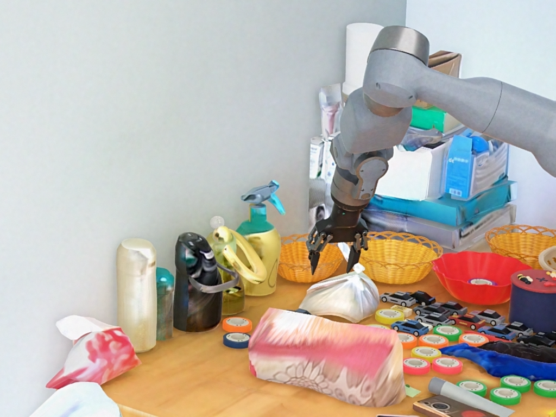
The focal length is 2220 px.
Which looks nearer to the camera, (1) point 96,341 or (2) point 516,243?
(1) point 96,341

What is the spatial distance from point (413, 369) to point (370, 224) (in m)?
0.66

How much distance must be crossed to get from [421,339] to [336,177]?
0.37 meters

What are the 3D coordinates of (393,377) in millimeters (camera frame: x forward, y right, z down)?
(3692, 192, 282)

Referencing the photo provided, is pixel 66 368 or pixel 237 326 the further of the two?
pixel 237 326

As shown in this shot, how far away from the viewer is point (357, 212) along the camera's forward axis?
3.86 metres

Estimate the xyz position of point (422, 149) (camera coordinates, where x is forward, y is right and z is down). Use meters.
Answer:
(4.336, 0.282, -0.116)

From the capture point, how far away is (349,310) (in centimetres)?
405.2

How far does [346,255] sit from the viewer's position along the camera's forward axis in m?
4.10

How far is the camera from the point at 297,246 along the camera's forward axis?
4.36 meters

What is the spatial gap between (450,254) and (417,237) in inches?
4.08

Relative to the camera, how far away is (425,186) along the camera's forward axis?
4.37m

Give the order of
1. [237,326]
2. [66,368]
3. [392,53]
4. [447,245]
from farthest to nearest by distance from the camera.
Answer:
[447,245]
[237,326]
[66,368]
[392,53]

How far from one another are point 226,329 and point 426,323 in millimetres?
373

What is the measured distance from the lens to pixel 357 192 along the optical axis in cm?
377.3

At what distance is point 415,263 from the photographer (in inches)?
166.26

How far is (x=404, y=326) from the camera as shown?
13.210 ft
